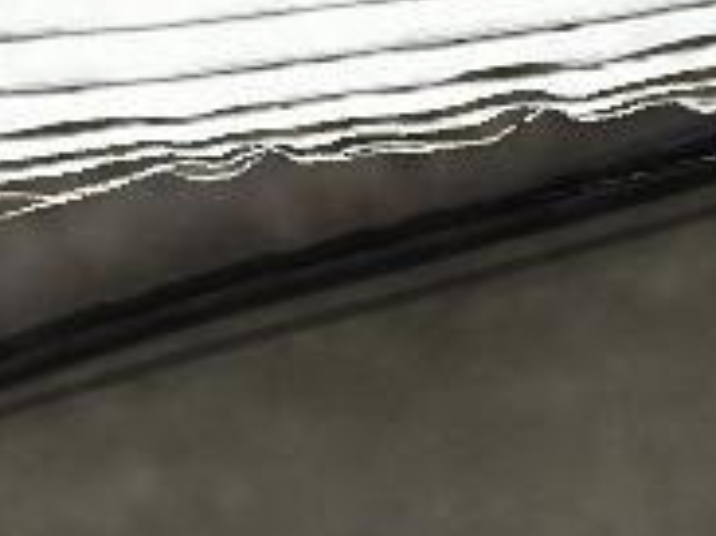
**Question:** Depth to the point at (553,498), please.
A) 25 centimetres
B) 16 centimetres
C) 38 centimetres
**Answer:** C

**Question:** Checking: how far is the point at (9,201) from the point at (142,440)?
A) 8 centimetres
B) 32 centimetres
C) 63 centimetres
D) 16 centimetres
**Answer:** D

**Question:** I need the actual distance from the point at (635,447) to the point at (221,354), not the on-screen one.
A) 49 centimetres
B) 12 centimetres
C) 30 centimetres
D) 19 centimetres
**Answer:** B

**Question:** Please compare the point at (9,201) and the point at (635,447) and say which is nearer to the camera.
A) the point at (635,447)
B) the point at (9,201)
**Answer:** B

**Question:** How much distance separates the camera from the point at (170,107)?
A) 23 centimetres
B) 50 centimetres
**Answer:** A

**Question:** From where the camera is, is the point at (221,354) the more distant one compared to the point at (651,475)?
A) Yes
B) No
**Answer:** A

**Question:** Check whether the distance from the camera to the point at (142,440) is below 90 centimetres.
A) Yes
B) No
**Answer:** A

